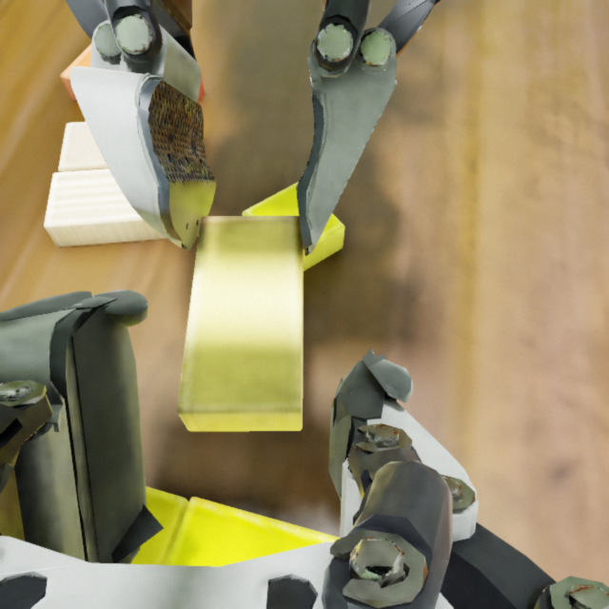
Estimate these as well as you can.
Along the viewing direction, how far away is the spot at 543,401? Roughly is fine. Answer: approximately 20 centimeters
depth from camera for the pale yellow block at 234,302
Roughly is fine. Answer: approximately 14 centimeters
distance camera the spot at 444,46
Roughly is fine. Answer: approximately 30 centimeters
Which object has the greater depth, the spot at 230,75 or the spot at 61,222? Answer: the spot at 230,75
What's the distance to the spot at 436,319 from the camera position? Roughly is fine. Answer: approximately 21 centimeters
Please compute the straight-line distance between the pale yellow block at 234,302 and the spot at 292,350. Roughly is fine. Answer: approximately 2 centimeters
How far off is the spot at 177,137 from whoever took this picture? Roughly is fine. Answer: approximately 14 centimeters
